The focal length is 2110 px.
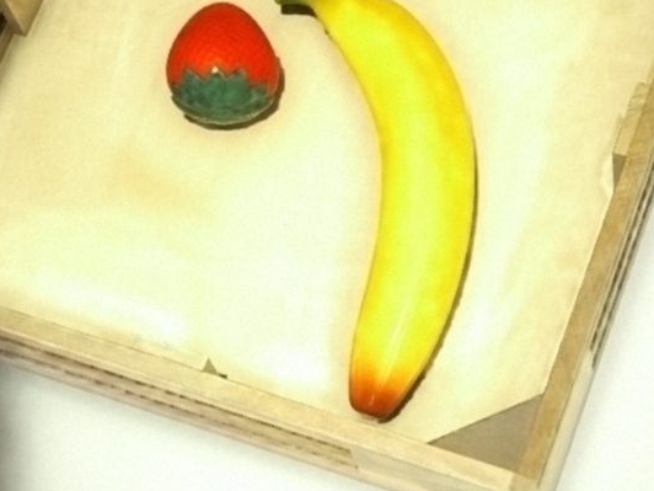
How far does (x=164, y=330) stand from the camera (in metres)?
0.816

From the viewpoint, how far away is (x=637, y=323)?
0.797 m

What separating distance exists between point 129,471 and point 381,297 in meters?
0.120

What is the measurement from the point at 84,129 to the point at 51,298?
0.239 feet

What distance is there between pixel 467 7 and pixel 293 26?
71 millimetres

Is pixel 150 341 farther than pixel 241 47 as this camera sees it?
No

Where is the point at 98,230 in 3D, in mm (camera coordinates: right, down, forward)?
(-90, -6, 836)

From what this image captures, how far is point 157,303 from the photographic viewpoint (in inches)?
32.30

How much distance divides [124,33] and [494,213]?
174 mm

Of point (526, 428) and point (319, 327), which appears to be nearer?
point (526, 428)

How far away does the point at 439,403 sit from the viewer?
0.790 metres

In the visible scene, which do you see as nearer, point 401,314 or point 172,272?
point 401,314

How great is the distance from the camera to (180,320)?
816 mm

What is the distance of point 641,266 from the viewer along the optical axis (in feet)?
2.641

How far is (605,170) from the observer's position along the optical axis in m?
0.816

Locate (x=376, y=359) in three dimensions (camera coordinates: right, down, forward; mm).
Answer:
(18, 42, 769)

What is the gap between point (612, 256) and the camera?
29.54 inches

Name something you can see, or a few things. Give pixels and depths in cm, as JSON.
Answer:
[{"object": "red strawberry", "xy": [230, 80], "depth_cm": 81.1}, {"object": "yellow banana", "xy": [401, 278], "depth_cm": 77.2}]
